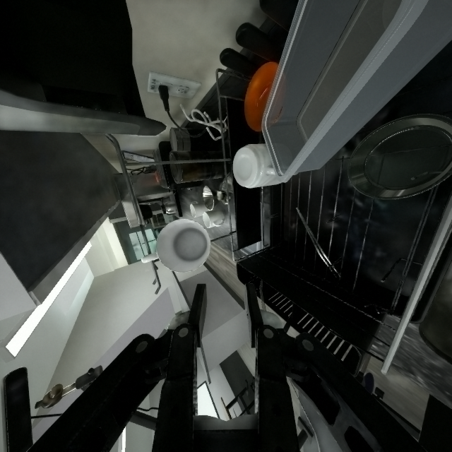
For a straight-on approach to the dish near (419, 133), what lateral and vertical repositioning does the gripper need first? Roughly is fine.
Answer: Right: 21 centimeters and up: 14 centimeters
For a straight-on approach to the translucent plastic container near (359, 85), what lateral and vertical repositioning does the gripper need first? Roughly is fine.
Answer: Right: 10 centimeters and up: 16 centimeters
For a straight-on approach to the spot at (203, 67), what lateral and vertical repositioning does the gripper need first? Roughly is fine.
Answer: Left: 5 centimeters and up: 31 centimeters
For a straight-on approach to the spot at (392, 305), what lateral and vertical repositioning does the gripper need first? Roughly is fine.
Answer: Right: 24 centimeters and down: 8 centimeters
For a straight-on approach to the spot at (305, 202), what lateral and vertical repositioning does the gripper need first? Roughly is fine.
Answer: Right: 18 centimeters and up: 4 centimeters
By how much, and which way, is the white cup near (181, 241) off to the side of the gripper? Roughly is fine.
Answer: Left: 8 centimeters
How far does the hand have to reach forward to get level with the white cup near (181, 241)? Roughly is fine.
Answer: 14 centimeters
